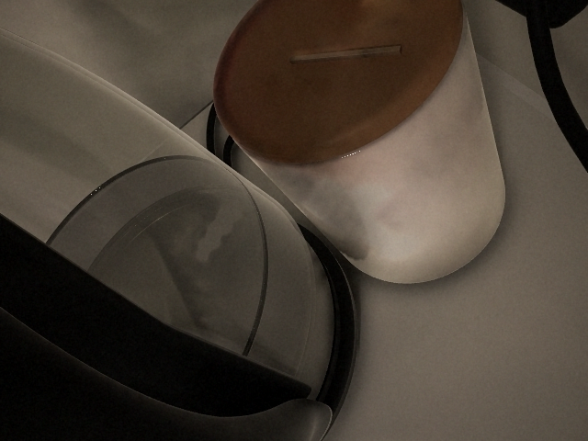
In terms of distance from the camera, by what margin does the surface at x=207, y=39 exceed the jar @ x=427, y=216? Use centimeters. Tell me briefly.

Something like 17.1 cm.

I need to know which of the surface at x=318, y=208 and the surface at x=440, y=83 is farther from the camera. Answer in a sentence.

The surface at x=318, y=208 is more distant.

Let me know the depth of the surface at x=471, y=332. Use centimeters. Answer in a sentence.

The surface at x=471, y=332 sits about 24.2 cm away.

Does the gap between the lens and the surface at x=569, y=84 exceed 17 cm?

Yep.

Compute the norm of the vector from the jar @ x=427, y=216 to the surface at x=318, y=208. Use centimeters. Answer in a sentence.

The distance is about 4.6 cm.

